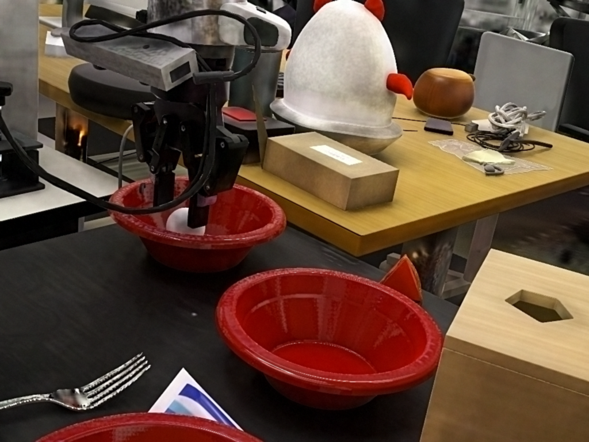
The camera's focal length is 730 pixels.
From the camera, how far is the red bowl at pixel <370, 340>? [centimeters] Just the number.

61.1

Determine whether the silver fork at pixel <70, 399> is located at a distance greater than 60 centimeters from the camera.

Nope.

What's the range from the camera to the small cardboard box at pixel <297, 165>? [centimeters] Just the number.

89.6

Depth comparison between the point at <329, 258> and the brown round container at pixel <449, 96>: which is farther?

brown round container at pixel <449, 96>

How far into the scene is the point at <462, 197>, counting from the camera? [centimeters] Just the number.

95.6

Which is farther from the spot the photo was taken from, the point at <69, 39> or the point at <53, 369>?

point at <69, 39>

